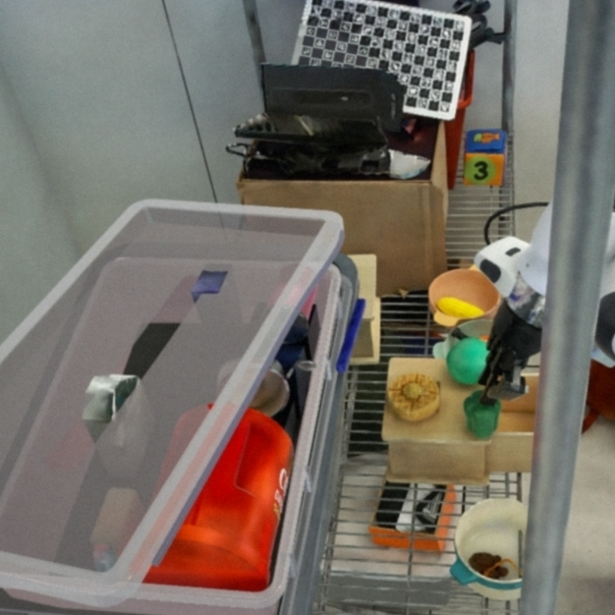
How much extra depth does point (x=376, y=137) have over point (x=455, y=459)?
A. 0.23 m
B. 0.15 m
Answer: A
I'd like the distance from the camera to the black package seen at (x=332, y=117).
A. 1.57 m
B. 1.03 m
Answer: A
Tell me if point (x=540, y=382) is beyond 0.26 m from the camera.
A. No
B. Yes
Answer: B
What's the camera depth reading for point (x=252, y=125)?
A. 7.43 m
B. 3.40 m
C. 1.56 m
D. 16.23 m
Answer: C
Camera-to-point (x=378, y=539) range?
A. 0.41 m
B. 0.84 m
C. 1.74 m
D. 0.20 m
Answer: C
